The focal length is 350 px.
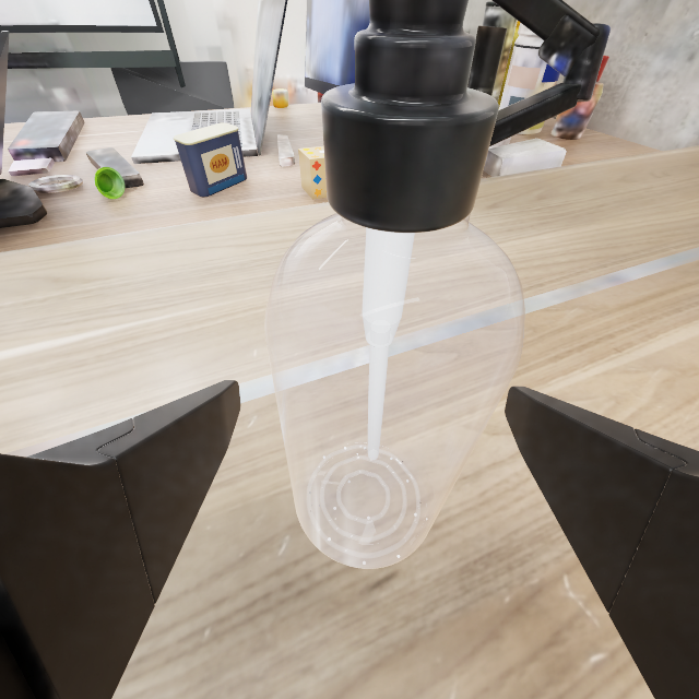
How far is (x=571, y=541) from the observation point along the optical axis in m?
0.083

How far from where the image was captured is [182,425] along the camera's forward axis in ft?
0.256

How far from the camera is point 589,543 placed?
7.8 cm

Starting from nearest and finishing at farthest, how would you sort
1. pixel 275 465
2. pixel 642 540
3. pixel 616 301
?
pixel 642 540 → pixel 275 465 → pixel 616 301

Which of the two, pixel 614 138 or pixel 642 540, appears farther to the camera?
pixel 614 138

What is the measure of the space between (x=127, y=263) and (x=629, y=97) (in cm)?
106.9

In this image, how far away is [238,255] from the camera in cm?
35.2

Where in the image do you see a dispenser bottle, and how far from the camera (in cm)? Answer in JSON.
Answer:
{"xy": [407, 392], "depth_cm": 7.1}

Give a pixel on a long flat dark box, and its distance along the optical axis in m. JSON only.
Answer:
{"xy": [35, 143], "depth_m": 0.643}

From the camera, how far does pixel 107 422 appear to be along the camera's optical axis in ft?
0.699

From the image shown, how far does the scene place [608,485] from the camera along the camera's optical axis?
0.072 m

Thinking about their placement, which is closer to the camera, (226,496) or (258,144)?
(226,496)

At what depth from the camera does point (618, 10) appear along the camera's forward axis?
761 millimetres

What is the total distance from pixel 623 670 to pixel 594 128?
1111mm

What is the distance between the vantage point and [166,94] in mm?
1503

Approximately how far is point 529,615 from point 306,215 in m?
0.405

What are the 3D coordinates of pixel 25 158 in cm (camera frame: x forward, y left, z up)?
(63.3, 58.9, 34.7)

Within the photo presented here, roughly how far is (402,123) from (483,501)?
7.24 inches

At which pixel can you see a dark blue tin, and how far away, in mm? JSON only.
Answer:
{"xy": [218, 170], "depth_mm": 541}

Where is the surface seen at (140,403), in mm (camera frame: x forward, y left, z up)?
(223, 134, -35)
